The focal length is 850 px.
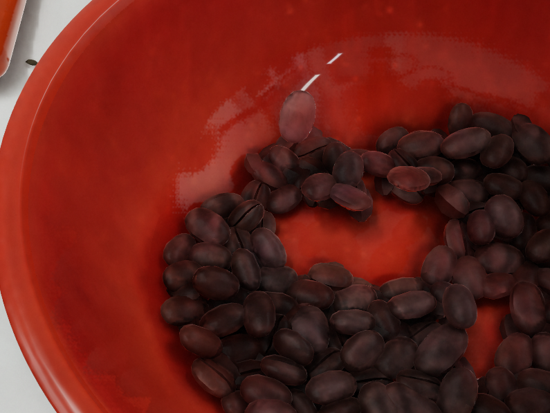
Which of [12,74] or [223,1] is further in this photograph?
[12,74]

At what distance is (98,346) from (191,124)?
0.072m

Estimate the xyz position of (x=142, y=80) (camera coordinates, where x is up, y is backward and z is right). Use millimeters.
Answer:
(30, -199, -31)

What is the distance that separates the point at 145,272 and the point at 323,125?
67 mm

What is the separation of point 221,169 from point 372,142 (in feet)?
0.141

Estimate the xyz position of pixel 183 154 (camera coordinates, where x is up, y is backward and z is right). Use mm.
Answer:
(13, -212, -23)

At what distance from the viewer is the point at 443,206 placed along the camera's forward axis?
213 millimetres

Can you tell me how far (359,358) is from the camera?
0.610 ft

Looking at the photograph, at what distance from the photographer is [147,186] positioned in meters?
0.203

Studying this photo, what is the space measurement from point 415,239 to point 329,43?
0.185 ft

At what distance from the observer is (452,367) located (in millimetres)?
187

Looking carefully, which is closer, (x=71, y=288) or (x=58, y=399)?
(x=58, y=399)

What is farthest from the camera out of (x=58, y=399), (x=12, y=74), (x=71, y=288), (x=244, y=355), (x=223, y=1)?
(x=12, y=74)

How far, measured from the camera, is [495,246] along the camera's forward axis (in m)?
0.208

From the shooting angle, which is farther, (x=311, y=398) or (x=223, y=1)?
(x=223, y=1)

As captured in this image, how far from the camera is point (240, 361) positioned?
0.187m

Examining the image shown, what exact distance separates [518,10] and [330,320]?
0.092 meters

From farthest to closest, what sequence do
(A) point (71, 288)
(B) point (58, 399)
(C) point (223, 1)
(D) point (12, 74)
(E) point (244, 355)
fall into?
(D) point (12, 74), (C) point (223, 1), (E) point (244, 355), (A) point (71, 288), (B) point (58, 399)

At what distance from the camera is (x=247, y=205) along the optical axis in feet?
0.682

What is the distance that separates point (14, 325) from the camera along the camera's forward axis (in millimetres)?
141

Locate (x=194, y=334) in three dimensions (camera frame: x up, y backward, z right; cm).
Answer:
(-2.7, -18.2, -1.7)

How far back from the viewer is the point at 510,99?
0.732 ft
